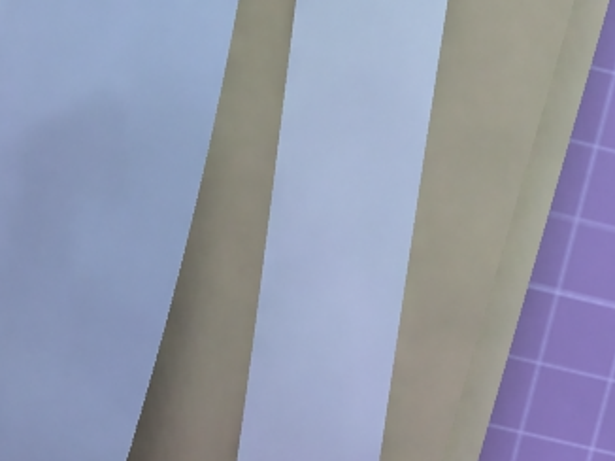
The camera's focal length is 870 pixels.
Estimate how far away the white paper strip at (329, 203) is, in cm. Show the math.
Physical span ≈ 1.9 cm
Edge pixels: (271, 195), (414, 216)
Span in pixels = √((414 − 271)² + (216 − 195)²) = 145 px
Depth = focal length × physical span / span in pixels = 870 × 1.9 / 145 = 11.4 cm
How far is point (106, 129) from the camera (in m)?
0.110
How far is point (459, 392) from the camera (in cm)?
11.5
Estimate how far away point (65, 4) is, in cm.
10.9
